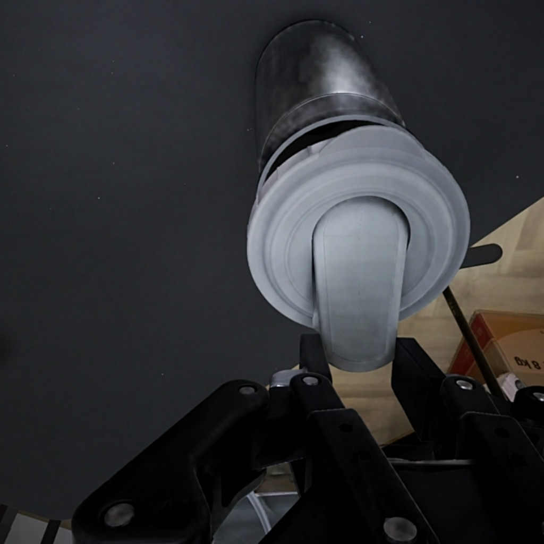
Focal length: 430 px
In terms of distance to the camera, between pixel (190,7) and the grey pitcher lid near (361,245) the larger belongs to pixel (190,7).
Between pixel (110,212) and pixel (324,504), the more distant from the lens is pixel (110,212).
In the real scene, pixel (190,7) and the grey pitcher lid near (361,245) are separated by 292 millimeters, point to point.
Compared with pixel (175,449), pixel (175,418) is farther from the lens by 586 millimeters.
